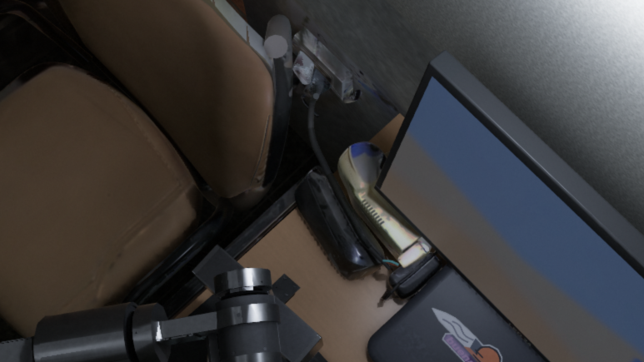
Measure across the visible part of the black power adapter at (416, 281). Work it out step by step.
True span ≈ 7.5 cm
Edge pixels: (399, 297), (440, 261)
Span in pixels = √((440 − 399)² + (297 − 261)²) = 55 px
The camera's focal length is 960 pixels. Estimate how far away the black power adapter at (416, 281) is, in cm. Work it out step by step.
Distance = focal length × true span ÷ span in pixels = 960 × 7.5 ÷ 55 = 130.9 cm
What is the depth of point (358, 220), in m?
1.325
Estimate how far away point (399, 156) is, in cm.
115.2
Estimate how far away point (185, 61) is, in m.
1.548
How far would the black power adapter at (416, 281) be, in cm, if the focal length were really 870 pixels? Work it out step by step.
Distance = focal length × true span ÷ span in pixels = 870 × 7.5 ÷ 55 = 118.6 cm
